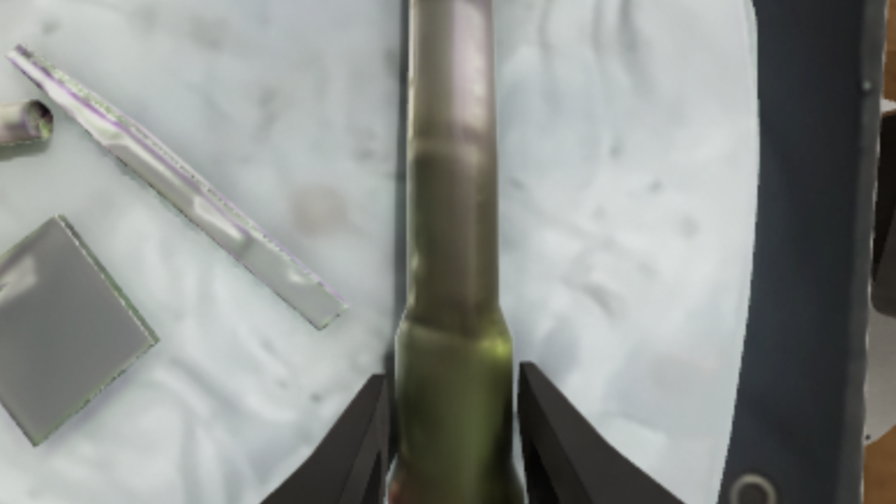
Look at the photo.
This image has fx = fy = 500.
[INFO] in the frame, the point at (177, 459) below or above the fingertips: below
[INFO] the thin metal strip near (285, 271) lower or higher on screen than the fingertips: higher
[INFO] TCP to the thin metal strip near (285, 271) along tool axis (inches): 0.7
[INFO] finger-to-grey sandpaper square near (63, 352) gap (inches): 3.7
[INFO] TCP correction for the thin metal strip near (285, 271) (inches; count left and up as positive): [+1.6, +0.7]
